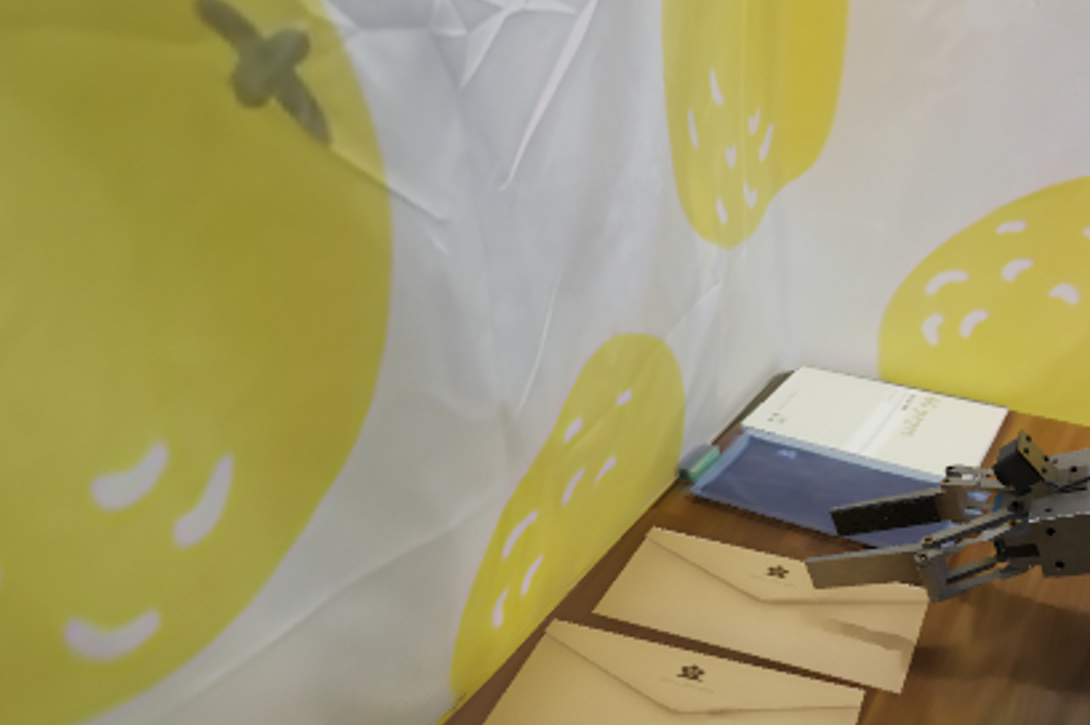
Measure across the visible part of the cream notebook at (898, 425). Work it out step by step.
True span ≈ 20.2 cm
Edge pixels: (766, 399), (991, 444)
Span in the image = √((991 - 766)² + (444 - 399)²) = 229 px
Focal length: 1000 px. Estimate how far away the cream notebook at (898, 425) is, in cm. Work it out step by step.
Depth = focal length · true span / span in the image = 1000 · 20.2 / 229 = 88.2 cm
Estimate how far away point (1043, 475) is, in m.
0.585
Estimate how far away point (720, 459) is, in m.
0.835
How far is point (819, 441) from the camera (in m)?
0.860
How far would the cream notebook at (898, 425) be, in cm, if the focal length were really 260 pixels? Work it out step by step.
Depth = focal length · true span / span in the image = 260 · 20.2 / 229 = 22.9 cm
